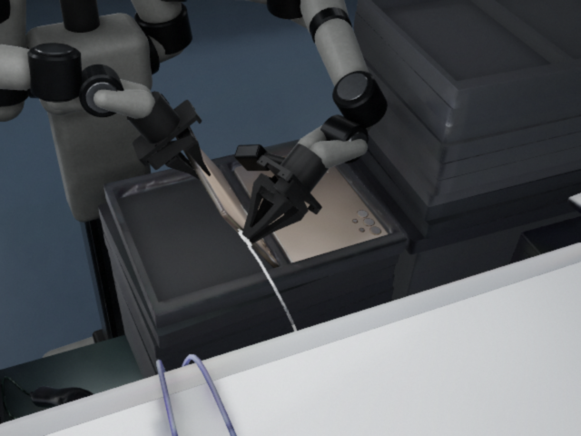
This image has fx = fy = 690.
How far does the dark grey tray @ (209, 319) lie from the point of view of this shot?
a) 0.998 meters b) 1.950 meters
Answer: a
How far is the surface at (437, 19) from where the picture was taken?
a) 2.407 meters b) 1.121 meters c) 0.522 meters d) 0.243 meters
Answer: b
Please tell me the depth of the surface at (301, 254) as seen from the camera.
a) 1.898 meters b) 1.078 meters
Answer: b
